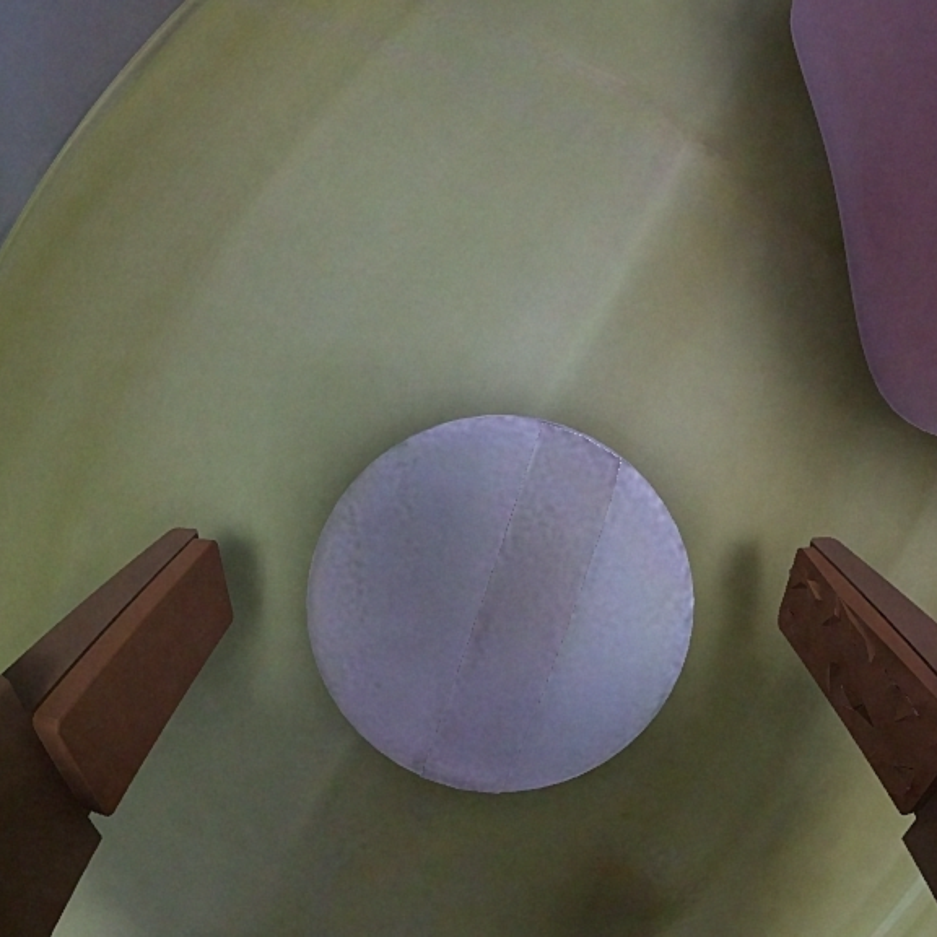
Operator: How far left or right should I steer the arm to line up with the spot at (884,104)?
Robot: Roughly 2.3 inches right.
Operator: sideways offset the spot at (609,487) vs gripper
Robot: Close to 0.6 inches right.
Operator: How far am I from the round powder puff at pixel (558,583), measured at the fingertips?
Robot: I estimate 0.4 inches.
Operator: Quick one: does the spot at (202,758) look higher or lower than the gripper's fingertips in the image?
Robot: In the image, the spot at (202,758) appears lower than the gripper's fingertips.
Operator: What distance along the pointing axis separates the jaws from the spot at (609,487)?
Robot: Looks like 0.5 inches.
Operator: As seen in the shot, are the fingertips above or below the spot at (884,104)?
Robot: The fingertips appear below the spot at (884,104) in the shot.
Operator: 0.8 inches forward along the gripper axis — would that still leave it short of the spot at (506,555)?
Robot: No
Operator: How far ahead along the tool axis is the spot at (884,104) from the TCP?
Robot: Close to 0.7 inches.
